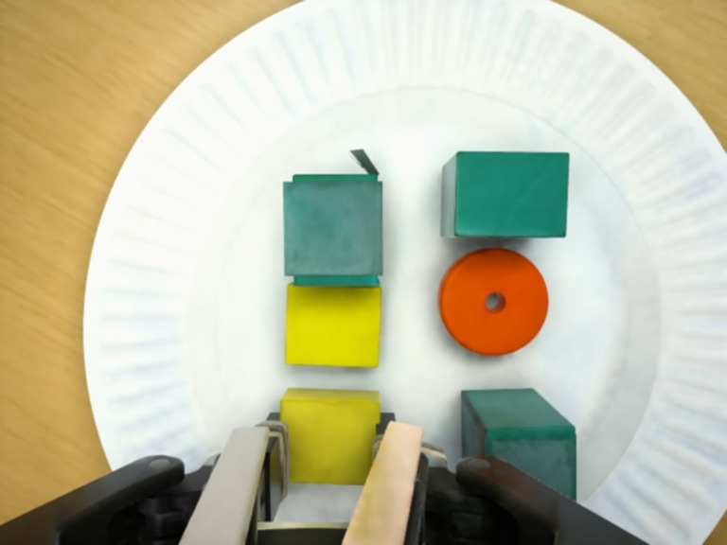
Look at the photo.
How far is it from the orange disc located at (469, 280) over to the green block located at (487, 188)?
[1] 23mm
[2] 36mm
[3] 14mm
[4] 58mm
2
Estimate the distance between the camera and the orange disc located at (469, 280).
[1] 102mm
[2] 182mm
[3] 57mm
2
How long would a straight line from the spot at pixel (722, 394) to the spot at pixel (542, 24) be?
[1] 62mm
[2] 134mm
[3] 42mm
[4] 91mm
2
Which of the spot at pixel (517, 421) and the spot at pixel (35, 123) is the camera farther from?
[1] the spot at pixel (35, 123)
[2] the spot at pixel (517, 421)
1
Tell me how far into the scene the green block located at (487, 188) sits, measured from the camera.
[1] 73mm
[2] 343mm
[3] 745mm
[4] 158mm
4
Let me check the distance from the spot at pixel (35, 123) to the spot at pixel (349, 3).
[1] 117mm
[2] 211mm
1
